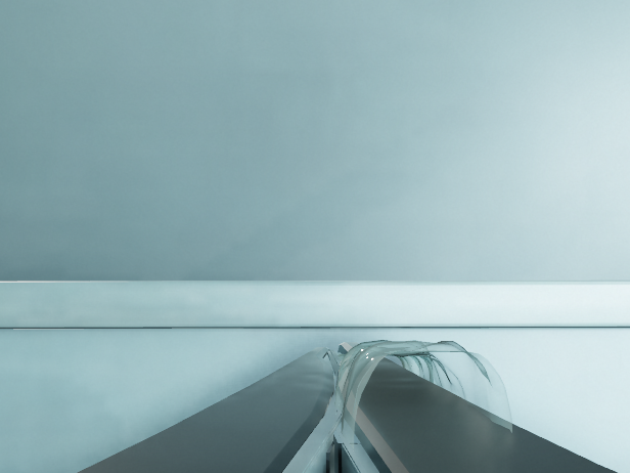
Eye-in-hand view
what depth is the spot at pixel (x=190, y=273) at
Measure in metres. About 0.106 m
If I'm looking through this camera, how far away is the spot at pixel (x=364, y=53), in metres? About 0.110 m
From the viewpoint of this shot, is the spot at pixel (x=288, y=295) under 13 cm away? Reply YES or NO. YES
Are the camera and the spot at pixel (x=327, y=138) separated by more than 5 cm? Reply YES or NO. YES
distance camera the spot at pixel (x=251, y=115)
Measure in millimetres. About 109 mm
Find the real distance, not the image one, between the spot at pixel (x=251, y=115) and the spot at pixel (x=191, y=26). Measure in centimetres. About 1.2 cm
